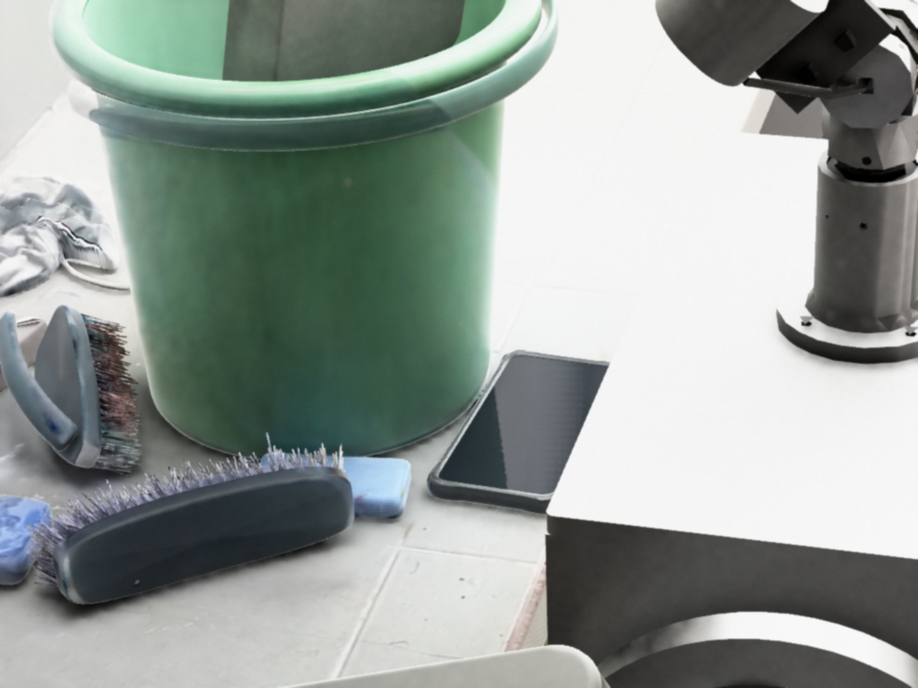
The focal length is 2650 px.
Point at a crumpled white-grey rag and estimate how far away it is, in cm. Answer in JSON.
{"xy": [29, 209], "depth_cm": 199.8}
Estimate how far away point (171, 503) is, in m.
1.601
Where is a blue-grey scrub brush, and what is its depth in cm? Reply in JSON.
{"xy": [83, 434], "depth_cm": 170.0}
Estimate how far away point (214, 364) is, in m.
1.699
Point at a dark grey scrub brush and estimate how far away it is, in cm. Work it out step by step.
Pixel: (261, 524)
Opposite edges: (36, 561), (345, 473)
Apparent span = √((345 - 36)² + (561 - 473)²) = 321 px
True span ≈ 19.4 cm
Distance = focal length · true span / apparent span = 2650 · 19.4 / 321 = 160.2 cm
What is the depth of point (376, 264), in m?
1.651
